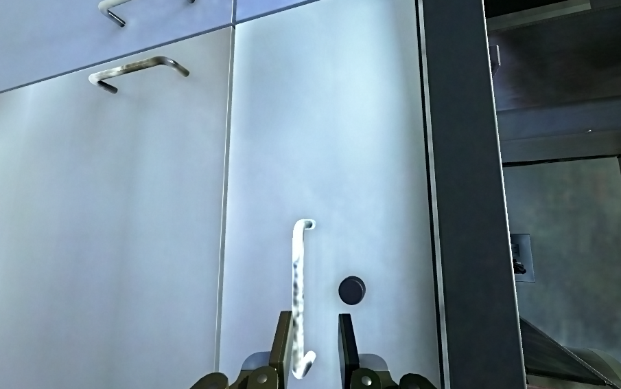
How far does the camera sit from the surface at (405,140), in centimeters? Just the number.
18.0
camera to the surface at (151,354) distance pls
(Unit: centimeters) Just the number.
23.0
Need to know the nearer one: the surface at (138,156) or the surface at (604,203).
surface at (138,156)
Next, the distance between the surface at (315,86) and the surface at (405,140). (Unit: centimeters) Just the number.
9.0
Quick check: how far is the surface at (151,354) from the surface at (112,148), in centimeters? Just the number.
21.6
Guess how far the surface at (315,86) is from the lens. (Unit: centimeters) Just the number.
21.0
What distance separates the surface at (30,237) from the camera, in centimeters? Just the number.
31.2
Report the depth value at the surface at (112,148). (Unit: centimeters) Just the number.
28.5
